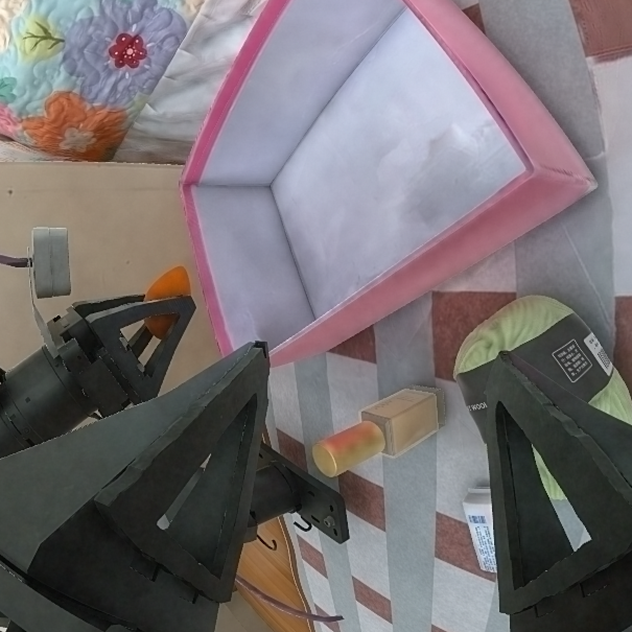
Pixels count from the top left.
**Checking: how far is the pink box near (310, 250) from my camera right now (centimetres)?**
37.2 centimetres

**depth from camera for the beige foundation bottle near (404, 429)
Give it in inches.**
9.8 inches

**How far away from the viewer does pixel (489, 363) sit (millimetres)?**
166 millimetres

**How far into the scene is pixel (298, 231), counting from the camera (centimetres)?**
38.5 centimetres

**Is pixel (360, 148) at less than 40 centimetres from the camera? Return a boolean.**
true

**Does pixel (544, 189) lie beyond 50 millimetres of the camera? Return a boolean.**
true

